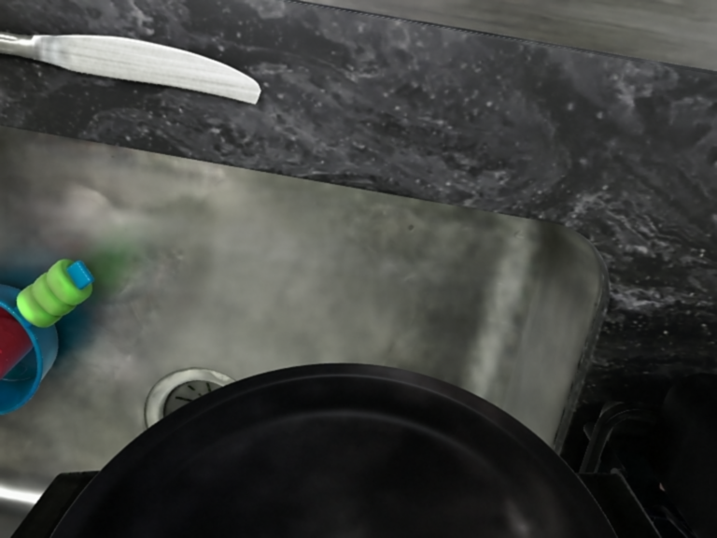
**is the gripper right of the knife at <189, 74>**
yes

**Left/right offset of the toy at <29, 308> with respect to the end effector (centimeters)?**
The horizontal offset in the image from the tool tip to the toy at <29, 308> is 26.1 centimeters left.

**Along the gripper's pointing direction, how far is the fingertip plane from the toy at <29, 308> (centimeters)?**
Looking down the gripper's axis, the fingertips are behind the toy at <29, 308> by 30.9 centimeters.

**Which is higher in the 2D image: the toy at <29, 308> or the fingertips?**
The toy at <29, 308> is higher in the 2D image.

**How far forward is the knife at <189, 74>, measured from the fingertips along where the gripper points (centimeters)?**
The along-axis distance from the fingertips to the knife at <189, 74> works out to 20.7 centimeters.

